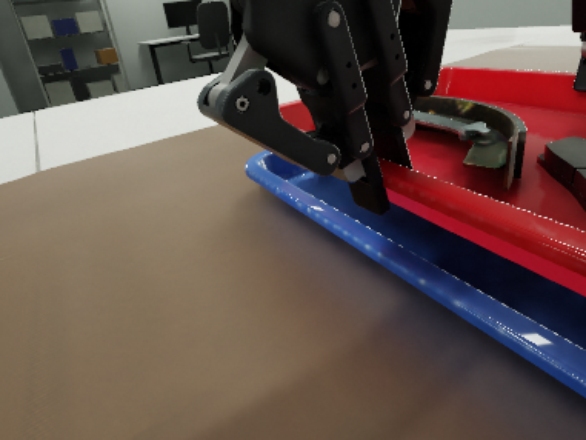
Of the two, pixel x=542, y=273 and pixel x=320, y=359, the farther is pixel x=320, y=359.
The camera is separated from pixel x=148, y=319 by 0.23 m.
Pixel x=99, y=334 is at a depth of 0.22 m.
